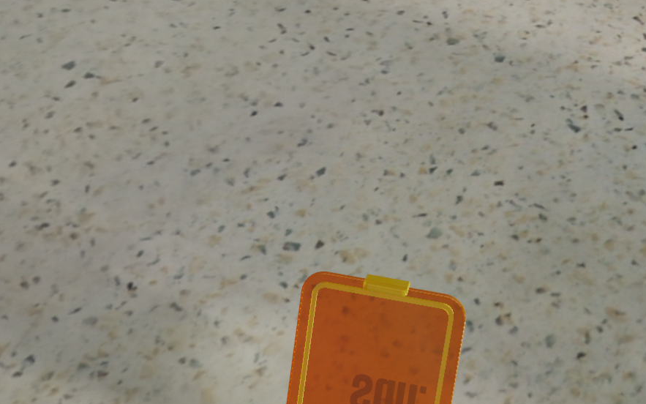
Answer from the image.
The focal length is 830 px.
distance to the spot at pixel (508, 37) minus distance to the spot at pixel (603, 199): 44 mm
depth reading for the spot at pixel (101, 280): 223 mm
the spot at pixel (536, 161) depth from viewpoint: 249 mm
measured depth of the spot at pixel (534, 57): 278 mm
the spot at pixel (183, 27) → the spot at pixel (33, 132) length: 65 mm
